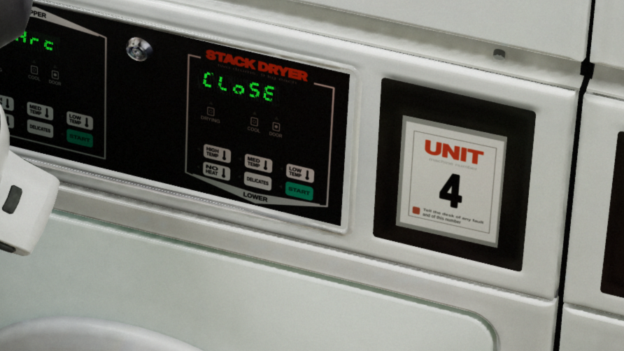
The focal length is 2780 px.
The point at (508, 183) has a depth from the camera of two hundred four centimetres.
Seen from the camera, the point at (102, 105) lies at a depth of two hundred fourteen centimetres.
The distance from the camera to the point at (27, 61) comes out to two hundred fifteen centimetres.
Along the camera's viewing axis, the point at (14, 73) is two hundred sixteen centimetres out.
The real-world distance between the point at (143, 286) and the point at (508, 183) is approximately thirty-four centimetres.
